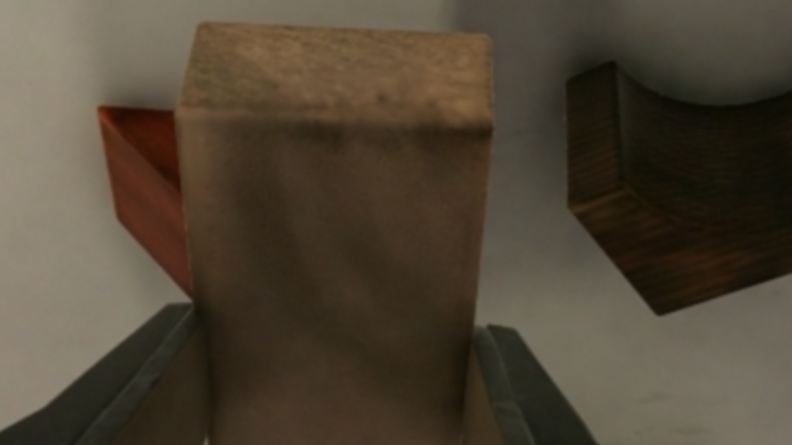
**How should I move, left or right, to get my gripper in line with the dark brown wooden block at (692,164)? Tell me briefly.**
Hmm, right.

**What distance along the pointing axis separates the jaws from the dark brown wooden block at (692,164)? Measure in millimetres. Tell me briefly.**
53 millimeters or so.

